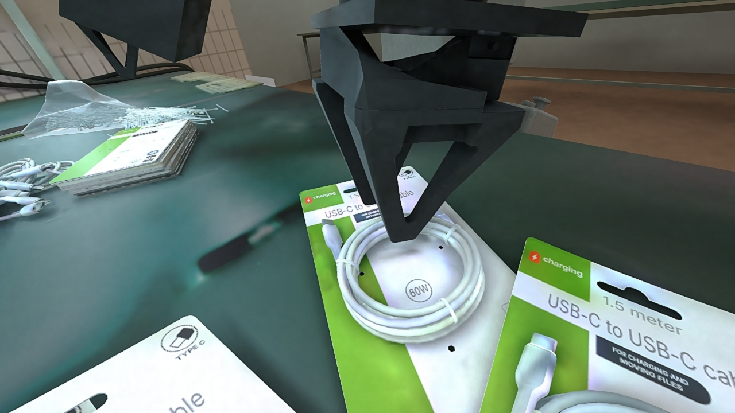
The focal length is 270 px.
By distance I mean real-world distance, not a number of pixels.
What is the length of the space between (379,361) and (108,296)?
7.17 inches

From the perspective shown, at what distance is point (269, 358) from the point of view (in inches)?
5.12

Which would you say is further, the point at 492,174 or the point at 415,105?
the point at 492,174

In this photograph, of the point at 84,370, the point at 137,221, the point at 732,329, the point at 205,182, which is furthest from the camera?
the point at 205,182

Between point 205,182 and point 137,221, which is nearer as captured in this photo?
point 137,221

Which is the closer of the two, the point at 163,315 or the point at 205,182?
the point at 163,315

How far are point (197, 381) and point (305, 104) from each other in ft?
1.669

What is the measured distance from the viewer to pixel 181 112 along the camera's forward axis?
20.91 inches

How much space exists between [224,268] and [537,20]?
20.3 centimetres

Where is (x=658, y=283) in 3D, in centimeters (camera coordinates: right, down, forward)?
(15.3, 4.0, 14.0)

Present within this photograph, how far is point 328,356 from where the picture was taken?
12.8 cm

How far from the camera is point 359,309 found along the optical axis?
0.392ft

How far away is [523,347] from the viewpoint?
0.358ft

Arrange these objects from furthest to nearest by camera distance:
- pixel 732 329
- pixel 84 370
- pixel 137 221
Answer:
pixel 137 221, pixel 84 370, pixel 732 329

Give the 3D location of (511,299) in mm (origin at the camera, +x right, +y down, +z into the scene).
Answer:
(67, 43, 125)

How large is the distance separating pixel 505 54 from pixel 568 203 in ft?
0.493

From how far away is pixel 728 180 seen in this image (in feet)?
0.664

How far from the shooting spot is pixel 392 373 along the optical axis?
0.113 meters

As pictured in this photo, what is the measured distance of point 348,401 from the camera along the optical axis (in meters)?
0.107

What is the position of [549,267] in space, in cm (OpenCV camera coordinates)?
(9.4, 3.1, 13.9)

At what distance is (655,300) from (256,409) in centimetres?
17.8

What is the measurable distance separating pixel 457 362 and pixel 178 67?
177.4cm

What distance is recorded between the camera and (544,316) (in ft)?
0.391
